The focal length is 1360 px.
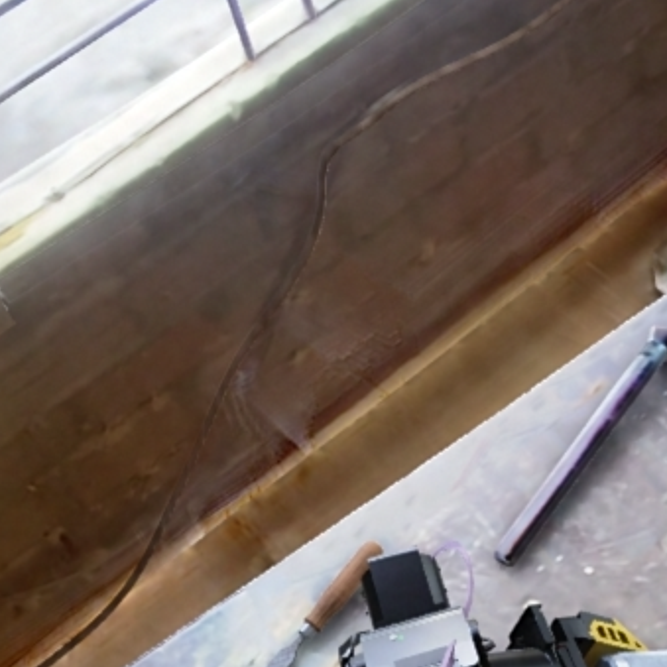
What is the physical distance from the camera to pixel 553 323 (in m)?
2.18

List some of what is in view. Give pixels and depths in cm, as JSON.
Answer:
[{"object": "hammer", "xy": [561, 477], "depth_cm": 118.4}, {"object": "chisel", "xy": [638, 664], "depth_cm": 94.1}, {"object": "flat file", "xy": [288, 654], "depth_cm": 113.8}]

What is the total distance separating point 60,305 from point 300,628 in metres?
0.64

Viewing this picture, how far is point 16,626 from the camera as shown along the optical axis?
1909 millimetres

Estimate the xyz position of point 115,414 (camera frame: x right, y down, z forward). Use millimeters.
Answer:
(-289, 107, 1798)

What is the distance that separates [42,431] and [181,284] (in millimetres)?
259

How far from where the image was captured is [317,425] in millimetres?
2088

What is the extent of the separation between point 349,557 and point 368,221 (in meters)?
0.79

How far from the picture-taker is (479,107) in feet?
6.26

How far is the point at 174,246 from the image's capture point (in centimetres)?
169.7

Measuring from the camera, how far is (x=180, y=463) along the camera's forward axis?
1936mm

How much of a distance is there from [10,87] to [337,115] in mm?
435

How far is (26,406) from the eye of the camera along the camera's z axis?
1.69 metres

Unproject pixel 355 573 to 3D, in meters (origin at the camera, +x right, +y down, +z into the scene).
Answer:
(0.019, 0.207, 1.161)

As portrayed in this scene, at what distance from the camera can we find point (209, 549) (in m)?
2.05
